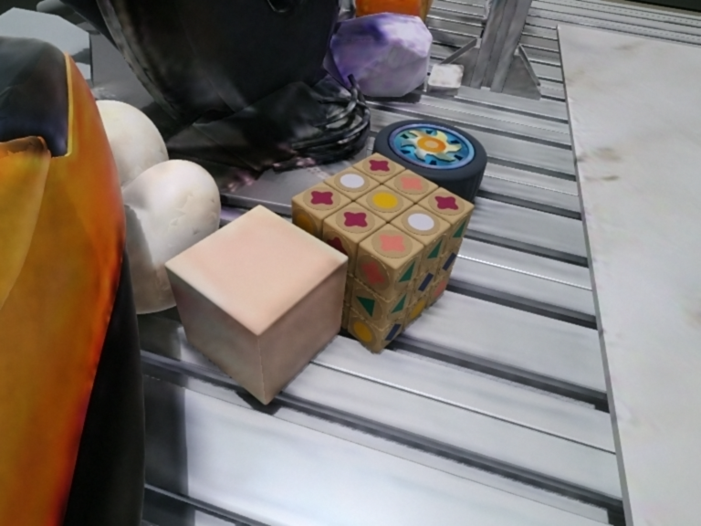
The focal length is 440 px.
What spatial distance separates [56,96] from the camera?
9.4cm

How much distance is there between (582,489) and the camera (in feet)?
0.53

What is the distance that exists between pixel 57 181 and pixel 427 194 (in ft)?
0.44

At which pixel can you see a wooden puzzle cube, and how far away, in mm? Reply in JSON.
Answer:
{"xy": [404, 223], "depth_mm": 171}

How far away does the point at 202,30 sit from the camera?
22.8 centimetres

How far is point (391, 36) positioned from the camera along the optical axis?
1.093 ft

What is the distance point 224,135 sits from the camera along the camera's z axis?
0.26m

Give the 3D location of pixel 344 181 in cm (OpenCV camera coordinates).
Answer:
(-0.3, -3.5, 18.7)

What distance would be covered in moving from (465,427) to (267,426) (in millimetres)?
76

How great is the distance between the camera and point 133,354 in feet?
0.35

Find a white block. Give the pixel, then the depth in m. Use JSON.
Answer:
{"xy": [441, 77], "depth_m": 0.388}

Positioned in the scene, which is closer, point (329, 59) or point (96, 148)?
point (96, 148)

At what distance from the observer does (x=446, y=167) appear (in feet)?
0.81

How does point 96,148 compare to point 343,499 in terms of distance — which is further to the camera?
point 343,499

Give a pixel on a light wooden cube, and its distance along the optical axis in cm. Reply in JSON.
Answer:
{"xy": [247, 315], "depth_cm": 14.2}

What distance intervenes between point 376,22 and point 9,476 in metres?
0.37

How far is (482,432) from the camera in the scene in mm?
171

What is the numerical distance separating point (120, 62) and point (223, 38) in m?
0.17

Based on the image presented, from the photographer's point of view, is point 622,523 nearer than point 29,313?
No

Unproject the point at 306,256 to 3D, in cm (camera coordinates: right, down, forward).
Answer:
(-1.6, -0.3, 16.4)
